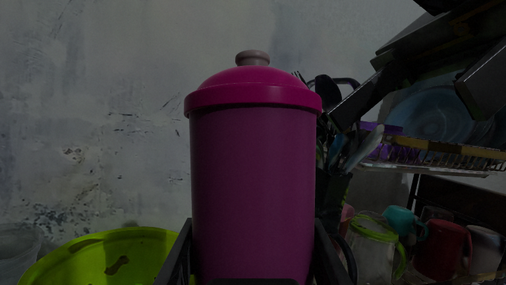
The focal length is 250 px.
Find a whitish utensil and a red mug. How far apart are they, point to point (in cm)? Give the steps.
Whitish utensil: pixel (363, 153), depth ≈ 32.4 cm
Red mug: pixel (449, 239), depth ≈ 46.7 cm
Offset across the image ≈ 28.1 cm
Depth offset = 46.7 - 32.4 = 14.3 cm
Straight-line distance = sqrt(offset across the image^2 + depth offset^2) = sqrt(28.1^2 + 14.3^2) = 31.5 cm
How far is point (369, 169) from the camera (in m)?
0.389
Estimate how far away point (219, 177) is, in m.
0.112
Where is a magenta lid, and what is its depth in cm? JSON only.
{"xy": [220, 89], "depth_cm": 11.0}
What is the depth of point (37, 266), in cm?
32.2
